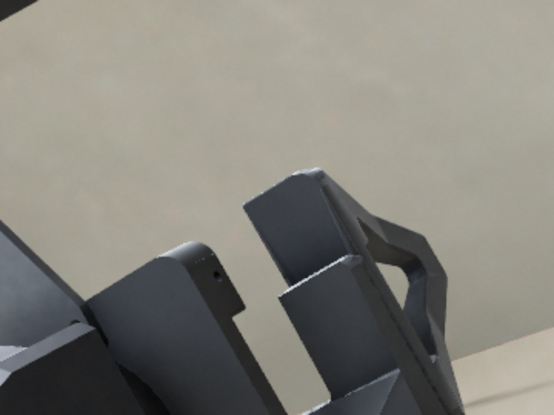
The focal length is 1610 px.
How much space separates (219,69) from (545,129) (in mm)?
263

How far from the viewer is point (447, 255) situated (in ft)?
4.578

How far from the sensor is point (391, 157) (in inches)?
52.52

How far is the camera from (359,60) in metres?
1.276

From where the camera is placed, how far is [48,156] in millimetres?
1386

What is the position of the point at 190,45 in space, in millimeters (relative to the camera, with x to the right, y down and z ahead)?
(-70, -130, 1289)

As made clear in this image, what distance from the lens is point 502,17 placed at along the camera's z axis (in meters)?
1.232

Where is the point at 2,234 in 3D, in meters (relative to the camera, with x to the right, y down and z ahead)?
(-0.061, 0.006, 0.356)

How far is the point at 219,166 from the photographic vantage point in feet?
4.483

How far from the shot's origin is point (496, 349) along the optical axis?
4.772 feet

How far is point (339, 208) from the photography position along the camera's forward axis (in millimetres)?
355

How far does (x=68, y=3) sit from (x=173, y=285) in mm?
964

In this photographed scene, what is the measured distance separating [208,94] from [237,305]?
3.208 ft

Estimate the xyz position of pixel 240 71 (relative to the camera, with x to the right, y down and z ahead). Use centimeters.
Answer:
(-2.9, -10.9, 129.8)

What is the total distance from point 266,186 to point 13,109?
0.225 metres

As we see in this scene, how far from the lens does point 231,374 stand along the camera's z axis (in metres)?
0.341
